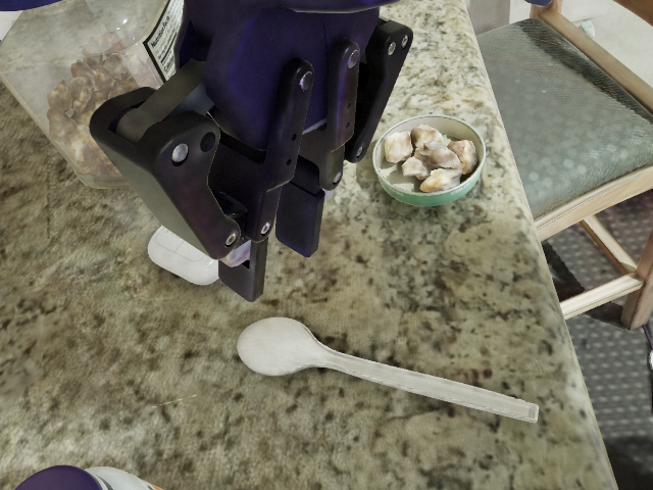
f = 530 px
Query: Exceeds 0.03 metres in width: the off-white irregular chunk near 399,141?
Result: no
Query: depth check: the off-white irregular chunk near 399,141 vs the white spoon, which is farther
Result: the off-white irregular chunk
